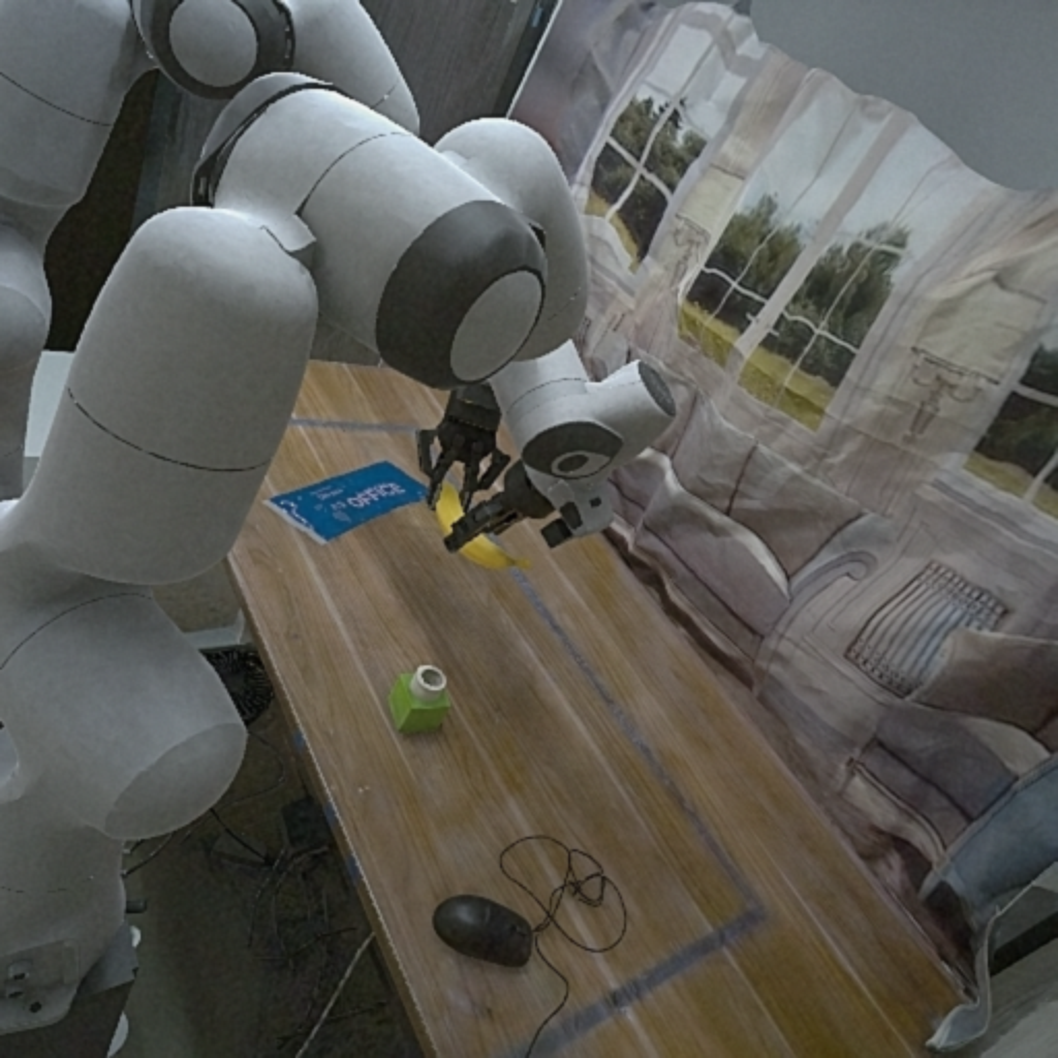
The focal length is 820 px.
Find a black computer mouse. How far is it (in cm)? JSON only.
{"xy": [472, 916], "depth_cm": 84.8}
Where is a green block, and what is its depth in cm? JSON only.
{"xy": [414, 709], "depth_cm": 100.6}
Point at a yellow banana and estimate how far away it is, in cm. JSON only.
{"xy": [480, 550], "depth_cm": 104.4}
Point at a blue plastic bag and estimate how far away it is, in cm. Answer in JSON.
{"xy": [348, 505], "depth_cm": 132.7}
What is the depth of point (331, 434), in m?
1.475
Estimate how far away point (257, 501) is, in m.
1.251
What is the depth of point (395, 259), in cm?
40.2
